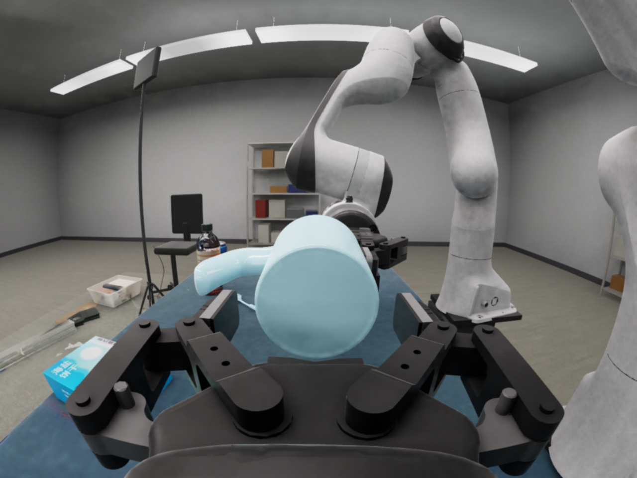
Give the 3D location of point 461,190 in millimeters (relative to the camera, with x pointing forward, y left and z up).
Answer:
(529, -296, 100)

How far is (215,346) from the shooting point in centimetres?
7.8

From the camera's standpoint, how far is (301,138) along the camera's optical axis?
43.9 cm

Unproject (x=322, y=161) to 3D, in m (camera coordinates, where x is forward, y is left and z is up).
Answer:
(0.429, -0.006, 0.122)

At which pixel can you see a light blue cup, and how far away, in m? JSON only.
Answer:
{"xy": [331, 286], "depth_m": 0.149}

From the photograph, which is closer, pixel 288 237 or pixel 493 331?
pixel 493 331

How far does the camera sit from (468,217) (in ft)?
1.903

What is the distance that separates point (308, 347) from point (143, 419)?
4.33 inches

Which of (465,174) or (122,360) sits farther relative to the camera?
(465,174)

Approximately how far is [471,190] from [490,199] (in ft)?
0.444

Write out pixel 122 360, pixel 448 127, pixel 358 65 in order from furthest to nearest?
pixel 448 127, pixel 358 65, pixel 122 360

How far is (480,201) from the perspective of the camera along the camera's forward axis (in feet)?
1.958

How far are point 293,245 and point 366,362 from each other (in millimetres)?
379

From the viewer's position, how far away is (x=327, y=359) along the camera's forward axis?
462 millimetres

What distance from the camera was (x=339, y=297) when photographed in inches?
5.93

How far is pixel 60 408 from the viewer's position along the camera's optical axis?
23.3cm

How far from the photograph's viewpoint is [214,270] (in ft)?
0.635

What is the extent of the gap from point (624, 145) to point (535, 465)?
14.46 inches
